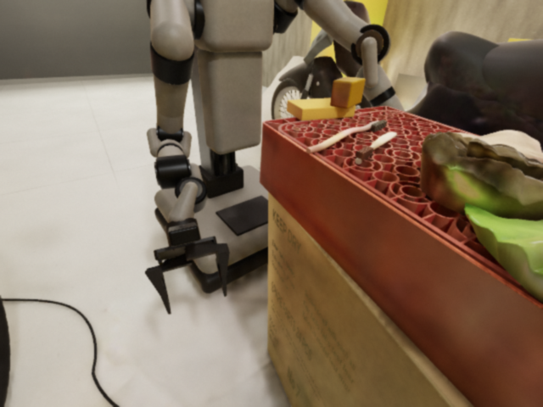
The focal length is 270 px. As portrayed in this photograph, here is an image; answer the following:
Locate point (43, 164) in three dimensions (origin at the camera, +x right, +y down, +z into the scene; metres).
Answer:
(-1.372, -0.233, 1.615)

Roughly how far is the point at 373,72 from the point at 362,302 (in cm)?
57.1

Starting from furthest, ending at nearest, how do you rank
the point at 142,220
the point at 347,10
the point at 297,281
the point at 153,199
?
1. the point at 153,199
2. the point at 142,220
3. the point at 347,10
4. the point at 297,281

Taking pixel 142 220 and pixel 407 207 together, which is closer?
pixel 407 207

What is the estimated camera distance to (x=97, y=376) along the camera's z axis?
2.250 feet

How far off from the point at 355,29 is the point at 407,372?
70.1cm

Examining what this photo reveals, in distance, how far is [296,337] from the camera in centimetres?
52.2

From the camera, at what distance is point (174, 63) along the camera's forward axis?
0.552 metres

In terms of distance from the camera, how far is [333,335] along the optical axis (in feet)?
1.256

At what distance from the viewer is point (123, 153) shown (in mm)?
1797

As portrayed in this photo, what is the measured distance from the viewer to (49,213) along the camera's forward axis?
4.042 ft

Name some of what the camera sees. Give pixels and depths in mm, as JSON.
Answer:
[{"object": "black power cord", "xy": [47, 301], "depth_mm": 850}, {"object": "pale yellow sponge", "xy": [320, 107], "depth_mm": 469}, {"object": "white toothbrush", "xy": [366, 150], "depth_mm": 330}, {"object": "dark yellow sponge", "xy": [344, 98], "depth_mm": 458}]

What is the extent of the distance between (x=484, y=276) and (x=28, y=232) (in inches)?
58.73

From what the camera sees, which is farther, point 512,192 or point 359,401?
point 359,401

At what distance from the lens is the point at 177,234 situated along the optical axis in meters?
0.379

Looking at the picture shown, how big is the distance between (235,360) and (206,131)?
2.177 ft

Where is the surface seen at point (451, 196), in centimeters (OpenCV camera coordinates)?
(16.6, -0.7, 24.7)

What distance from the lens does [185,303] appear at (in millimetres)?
870
